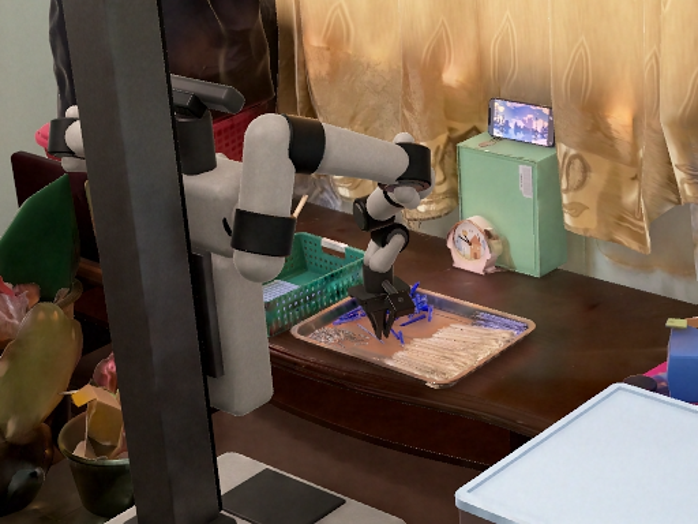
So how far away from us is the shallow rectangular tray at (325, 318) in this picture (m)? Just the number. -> 3.17
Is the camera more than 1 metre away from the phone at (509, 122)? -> yes
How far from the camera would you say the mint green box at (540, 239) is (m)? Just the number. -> 3.27
